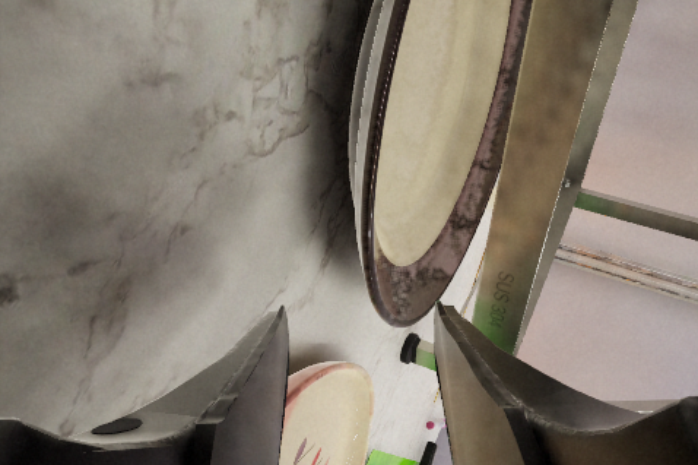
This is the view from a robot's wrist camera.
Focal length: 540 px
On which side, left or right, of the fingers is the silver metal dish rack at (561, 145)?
right
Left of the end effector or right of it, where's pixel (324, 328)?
left
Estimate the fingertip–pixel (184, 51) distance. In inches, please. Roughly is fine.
3 in
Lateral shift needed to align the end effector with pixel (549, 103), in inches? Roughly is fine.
3 in right
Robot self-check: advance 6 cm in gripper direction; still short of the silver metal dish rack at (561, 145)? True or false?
true
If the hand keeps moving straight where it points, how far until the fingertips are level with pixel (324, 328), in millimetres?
52 mm
